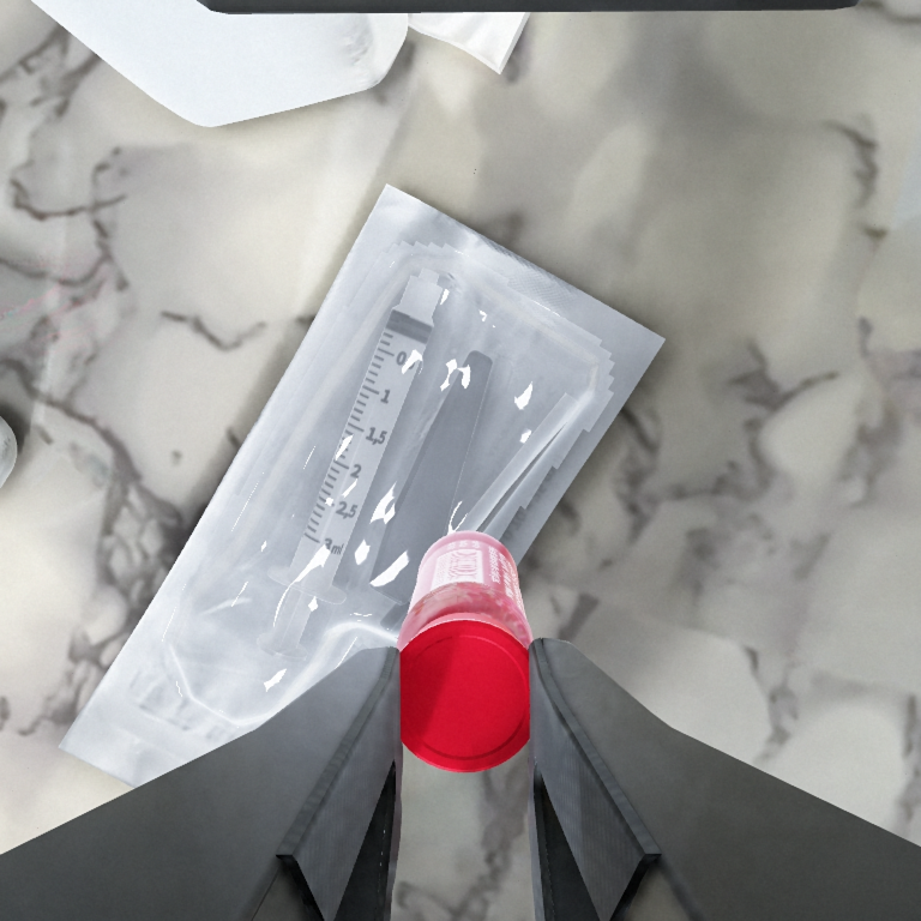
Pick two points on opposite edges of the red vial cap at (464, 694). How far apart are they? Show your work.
Real span ≈ 1.8 cm
Edges: (464, 613), (464, 771)
Span in pixels = 771 − 613 = 158 px
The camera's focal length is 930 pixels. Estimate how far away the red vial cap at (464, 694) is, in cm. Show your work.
Distance from the camera = focal length × real span ÷ span in pixels = 930 × 1.8 ÷ 158 = 10.6 cm
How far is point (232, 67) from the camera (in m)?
0.171
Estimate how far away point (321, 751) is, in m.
0.069
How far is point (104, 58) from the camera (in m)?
0.168
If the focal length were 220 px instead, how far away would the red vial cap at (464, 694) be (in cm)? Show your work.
Distance from the camera = focal length × real span ÷ span in pixels = 220 × 1.8 ÷ 158 = 2.5 cm
